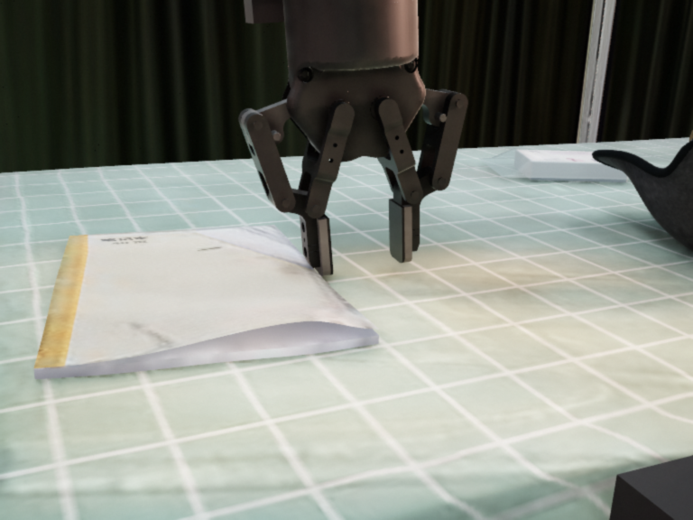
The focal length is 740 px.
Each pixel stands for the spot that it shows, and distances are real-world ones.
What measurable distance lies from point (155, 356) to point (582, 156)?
585 millimetres

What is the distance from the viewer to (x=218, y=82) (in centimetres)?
104.9

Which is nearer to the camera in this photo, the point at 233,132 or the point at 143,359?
the point at 143,359

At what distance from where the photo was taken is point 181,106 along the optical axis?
1.042 m

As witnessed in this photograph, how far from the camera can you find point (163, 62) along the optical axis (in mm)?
1017

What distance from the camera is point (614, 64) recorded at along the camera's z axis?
1.352 metres

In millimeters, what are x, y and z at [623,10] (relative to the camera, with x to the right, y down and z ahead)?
(494, -444, 1324)

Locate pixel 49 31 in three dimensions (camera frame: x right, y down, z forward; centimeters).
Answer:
(-38.2, -29.4, 95.6)

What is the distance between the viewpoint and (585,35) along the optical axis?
132.2cm

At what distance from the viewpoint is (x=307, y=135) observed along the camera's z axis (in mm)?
426

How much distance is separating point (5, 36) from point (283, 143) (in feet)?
1.288

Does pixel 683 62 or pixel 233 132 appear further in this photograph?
pixel 683 62

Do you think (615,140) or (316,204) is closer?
(316,204)

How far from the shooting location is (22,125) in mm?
979

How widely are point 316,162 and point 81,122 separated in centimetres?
67.0

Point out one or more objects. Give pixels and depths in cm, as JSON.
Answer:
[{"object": "white rectangular box", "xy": [509, 162], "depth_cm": 78.6}, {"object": "notebook", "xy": [239, 306], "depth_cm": 38.5}]

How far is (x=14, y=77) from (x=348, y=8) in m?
0.726

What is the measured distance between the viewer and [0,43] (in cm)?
94.2
